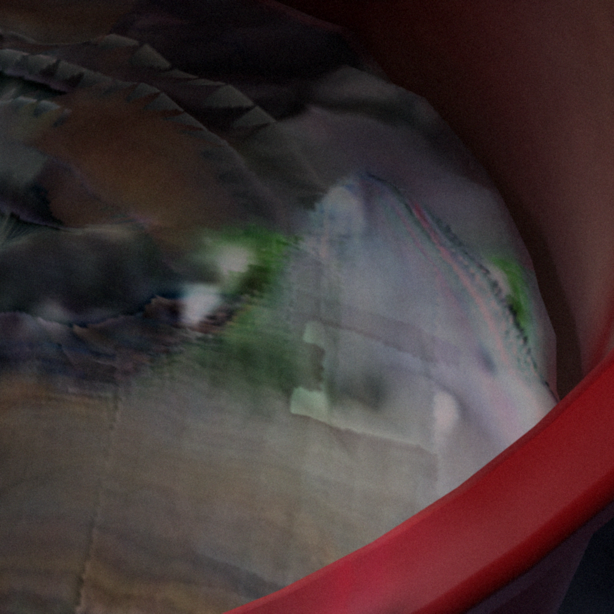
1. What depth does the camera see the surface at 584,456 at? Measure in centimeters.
38.2 cm
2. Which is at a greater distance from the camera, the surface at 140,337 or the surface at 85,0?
The surface at 85,0
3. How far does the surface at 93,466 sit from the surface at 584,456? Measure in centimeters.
20.4 cm
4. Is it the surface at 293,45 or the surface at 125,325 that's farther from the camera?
The surface at 293,45
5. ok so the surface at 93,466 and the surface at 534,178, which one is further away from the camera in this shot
The surface at 534,178
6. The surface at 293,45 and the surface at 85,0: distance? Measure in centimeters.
5.9 cm
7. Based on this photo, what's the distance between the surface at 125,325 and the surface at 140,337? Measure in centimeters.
0.5 cm
